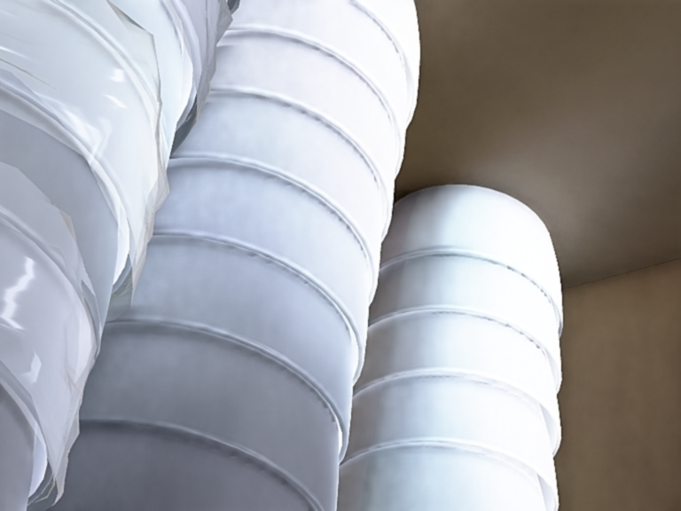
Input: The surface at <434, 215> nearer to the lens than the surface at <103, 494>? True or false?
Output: False.
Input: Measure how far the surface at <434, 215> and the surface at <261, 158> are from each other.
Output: Somewhere around 21.8 cm.
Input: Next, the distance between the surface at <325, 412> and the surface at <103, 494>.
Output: Straight line: 8.7 cm.
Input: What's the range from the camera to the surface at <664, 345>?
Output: Roughly 61.4 cm from the viewpoint.
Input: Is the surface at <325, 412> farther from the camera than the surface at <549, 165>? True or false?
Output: False.
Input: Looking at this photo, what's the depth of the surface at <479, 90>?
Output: About 57.0 cm from the camera.
